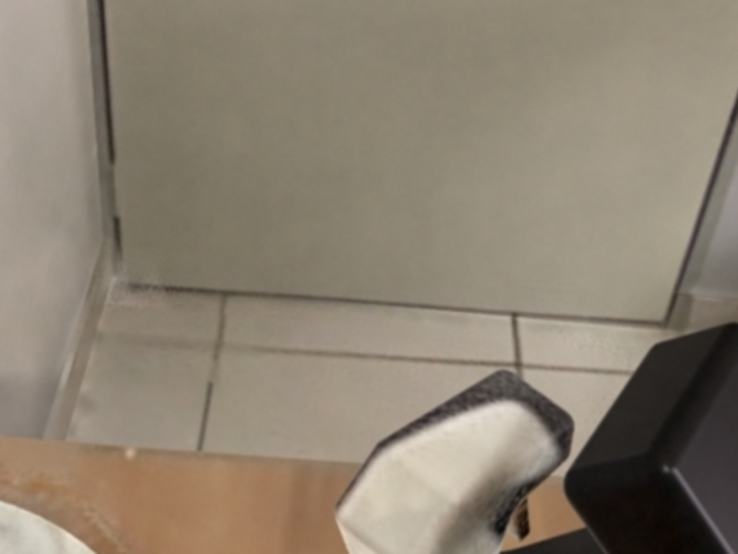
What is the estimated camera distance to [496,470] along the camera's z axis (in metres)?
0.247

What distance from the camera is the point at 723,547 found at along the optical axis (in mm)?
196

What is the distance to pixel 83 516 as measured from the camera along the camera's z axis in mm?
551

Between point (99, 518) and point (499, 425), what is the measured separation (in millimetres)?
333

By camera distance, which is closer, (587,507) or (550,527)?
(587,507)

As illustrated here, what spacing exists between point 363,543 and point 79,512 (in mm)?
333

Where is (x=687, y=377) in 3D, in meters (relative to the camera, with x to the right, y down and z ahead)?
(0.053, 0.017, 0.209)

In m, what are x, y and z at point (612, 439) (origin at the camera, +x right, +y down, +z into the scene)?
(0.040, 0.026, 0.207)

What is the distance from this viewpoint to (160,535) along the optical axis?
1.793 ft

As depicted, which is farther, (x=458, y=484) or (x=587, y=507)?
(x=458, y=484)

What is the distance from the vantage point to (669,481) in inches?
7.61

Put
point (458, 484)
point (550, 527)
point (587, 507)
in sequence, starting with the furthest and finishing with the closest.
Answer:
point (550, 527) > point (458, 484) > point (587, 507)

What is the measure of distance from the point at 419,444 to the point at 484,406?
19 millimetres

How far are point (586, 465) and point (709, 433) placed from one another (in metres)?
0.020

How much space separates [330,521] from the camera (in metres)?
0.558

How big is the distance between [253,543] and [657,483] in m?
0.374

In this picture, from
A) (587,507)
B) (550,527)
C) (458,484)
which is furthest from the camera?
(550,527)

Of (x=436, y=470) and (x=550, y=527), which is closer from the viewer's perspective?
(x=436, y=470)

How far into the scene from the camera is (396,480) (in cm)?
24.4

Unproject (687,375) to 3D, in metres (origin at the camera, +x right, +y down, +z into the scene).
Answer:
(0.053, 0.016, 0.210)

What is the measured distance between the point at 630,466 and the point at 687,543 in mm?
15

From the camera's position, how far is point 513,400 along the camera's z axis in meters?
0.262

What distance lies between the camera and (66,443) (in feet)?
1.894
